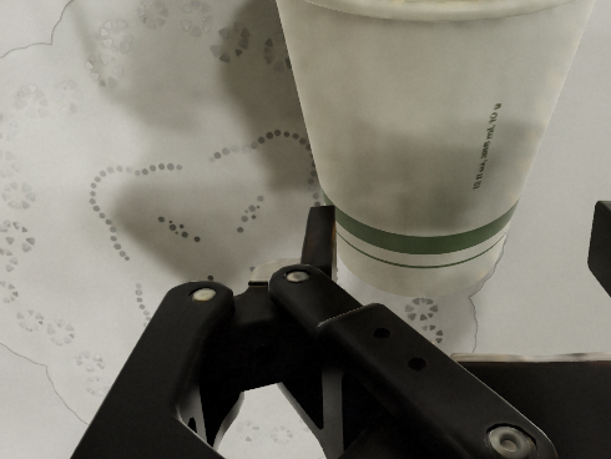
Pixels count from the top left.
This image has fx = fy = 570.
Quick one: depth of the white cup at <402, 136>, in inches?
~5 inches

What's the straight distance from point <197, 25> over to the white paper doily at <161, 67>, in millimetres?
~23 millimetres

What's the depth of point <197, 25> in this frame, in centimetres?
~22 centimetres

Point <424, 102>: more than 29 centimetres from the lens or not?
nope

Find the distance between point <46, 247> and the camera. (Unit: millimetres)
~264 millimetres

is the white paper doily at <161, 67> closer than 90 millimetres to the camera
nope

